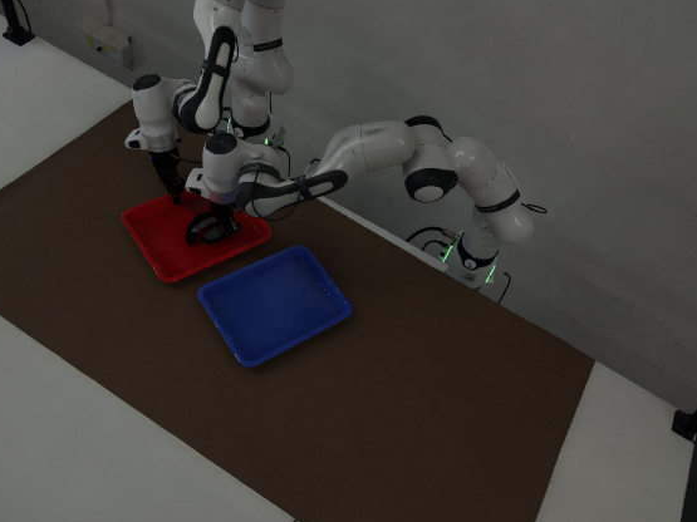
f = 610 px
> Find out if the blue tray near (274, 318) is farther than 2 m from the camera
No
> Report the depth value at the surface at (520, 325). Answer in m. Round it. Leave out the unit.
1.7
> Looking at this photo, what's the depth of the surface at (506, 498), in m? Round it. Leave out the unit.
1.4
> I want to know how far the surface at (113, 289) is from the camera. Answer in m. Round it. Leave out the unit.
1.5
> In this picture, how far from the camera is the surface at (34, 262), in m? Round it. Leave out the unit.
1.5
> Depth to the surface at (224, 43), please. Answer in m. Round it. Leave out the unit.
1.5
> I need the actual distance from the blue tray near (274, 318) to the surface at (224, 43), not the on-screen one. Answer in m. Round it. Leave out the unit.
0.7
